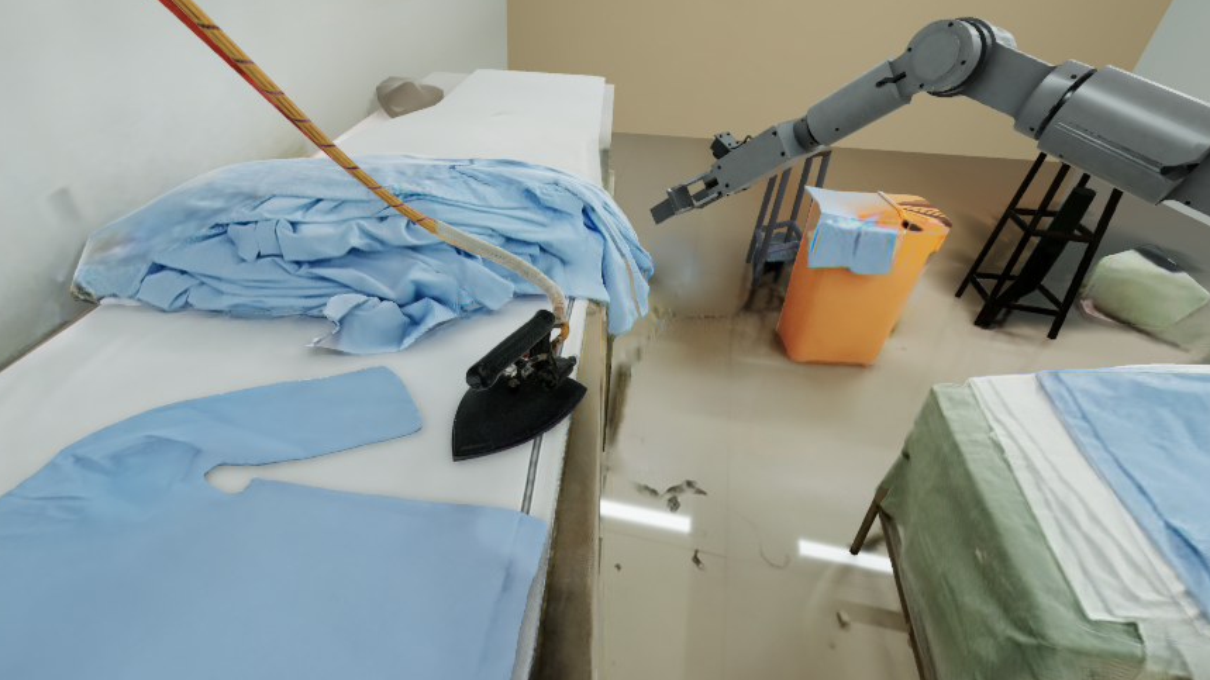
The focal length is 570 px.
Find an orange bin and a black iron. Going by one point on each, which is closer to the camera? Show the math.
Orange bin: at (861, 256), depth ≈ 198.2 cm
Black iron: at (526, 404), depth ≈ 72.6 cm
Depths: 72.6 < 198.2
Closer: black iron
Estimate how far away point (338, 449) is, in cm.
67.6
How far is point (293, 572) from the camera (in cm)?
54.4
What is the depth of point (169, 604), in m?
0.513
